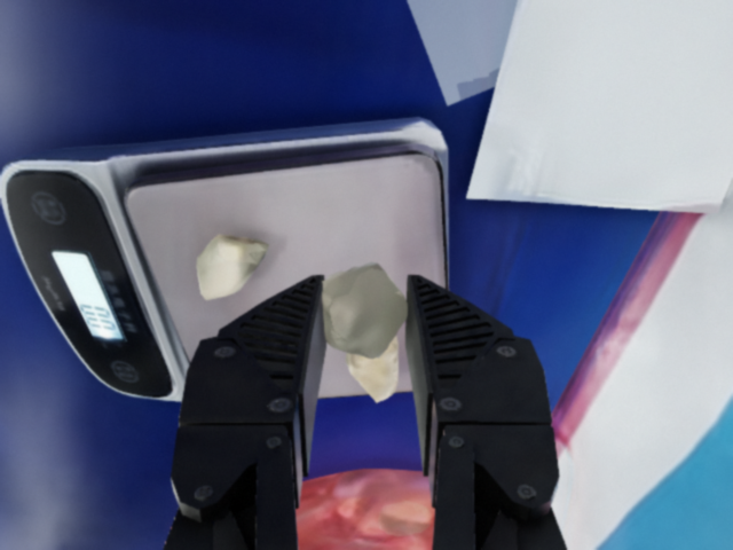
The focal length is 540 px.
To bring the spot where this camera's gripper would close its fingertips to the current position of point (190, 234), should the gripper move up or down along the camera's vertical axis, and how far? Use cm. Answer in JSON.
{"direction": "up", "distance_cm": 2.9}

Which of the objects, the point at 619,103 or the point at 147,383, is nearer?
the point at 619,103

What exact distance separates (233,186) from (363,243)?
0.180ft

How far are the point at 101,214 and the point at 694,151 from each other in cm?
25.5

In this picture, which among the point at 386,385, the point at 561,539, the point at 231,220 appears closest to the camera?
the point at 561,539

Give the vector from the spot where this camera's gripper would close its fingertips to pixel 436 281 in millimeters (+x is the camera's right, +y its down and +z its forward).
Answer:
(30, -10, 42)

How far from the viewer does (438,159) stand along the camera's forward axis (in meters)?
0.196

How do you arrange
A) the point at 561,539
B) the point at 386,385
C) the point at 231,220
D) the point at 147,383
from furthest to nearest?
the point at 147,383 > the point at 386,385 > the point at 231,220 > the point at 561,539

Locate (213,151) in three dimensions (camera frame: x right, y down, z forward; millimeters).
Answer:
(-60, -48, 212)

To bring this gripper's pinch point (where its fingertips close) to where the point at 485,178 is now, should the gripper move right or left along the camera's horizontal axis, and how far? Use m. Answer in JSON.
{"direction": "right", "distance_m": 0.053}

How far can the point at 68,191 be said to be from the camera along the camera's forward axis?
0.712 feet

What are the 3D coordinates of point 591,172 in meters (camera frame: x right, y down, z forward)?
(0.101, -0.046, 0.241)

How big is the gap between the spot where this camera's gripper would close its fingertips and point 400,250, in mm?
42

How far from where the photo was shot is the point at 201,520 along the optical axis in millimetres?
92

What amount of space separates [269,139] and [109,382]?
0.165 meters

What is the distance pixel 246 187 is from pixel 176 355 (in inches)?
4.23

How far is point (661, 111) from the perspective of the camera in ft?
0.744

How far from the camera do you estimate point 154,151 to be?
0.699ft

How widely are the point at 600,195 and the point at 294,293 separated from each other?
157 mm

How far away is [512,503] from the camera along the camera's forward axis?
93mm

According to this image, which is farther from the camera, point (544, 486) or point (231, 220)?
point (231, 220)

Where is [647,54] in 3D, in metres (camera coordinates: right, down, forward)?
(0.112, -0.088, 0.214)

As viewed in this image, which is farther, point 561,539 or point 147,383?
point 147,383

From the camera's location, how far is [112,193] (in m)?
0.217

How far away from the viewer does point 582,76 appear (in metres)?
0.218

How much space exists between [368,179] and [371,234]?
0.024 meters

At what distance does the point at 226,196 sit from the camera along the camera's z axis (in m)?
0.205
